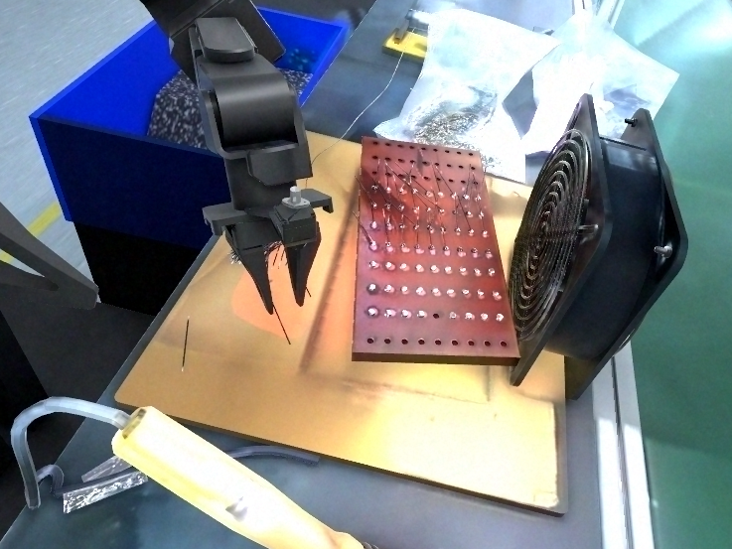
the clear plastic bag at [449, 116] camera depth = 800 millimetres.
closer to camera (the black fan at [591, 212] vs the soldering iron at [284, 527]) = The soldering iron.
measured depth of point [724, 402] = 544 millimetres.
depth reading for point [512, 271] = 595 millimetres.
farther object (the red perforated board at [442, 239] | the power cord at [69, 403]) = The red perforated board.
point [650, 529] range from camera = 446 millimetres.
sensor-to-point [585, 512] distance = 453 millimetres.
